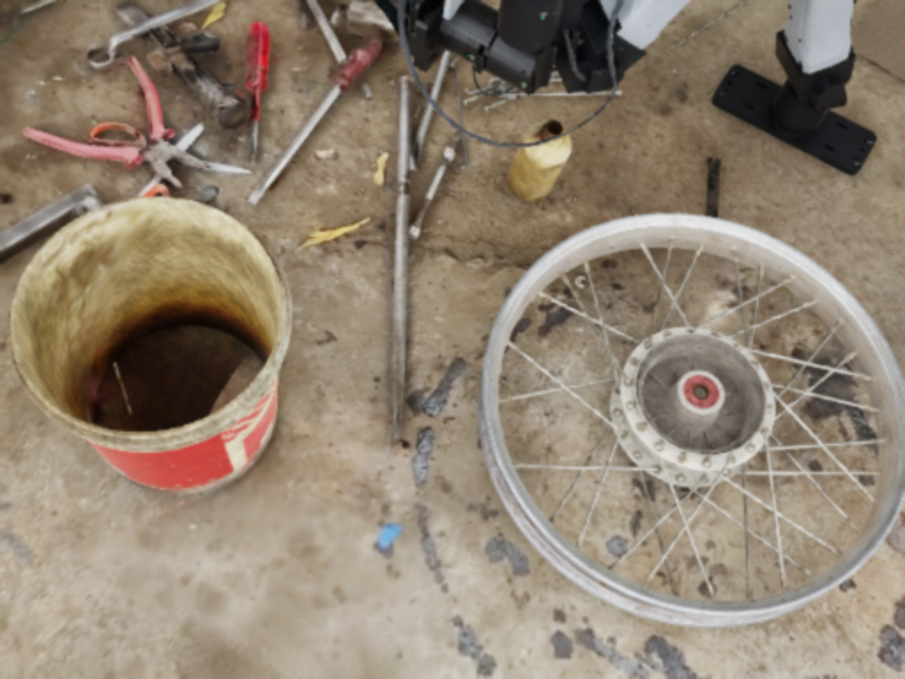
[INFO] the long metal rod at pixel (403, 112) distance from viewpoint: 118 cm
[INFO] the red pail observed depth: 94 cm
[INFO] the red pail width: 25 cm
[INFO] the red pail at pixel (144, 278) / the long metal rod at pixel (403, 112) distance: 40 cm
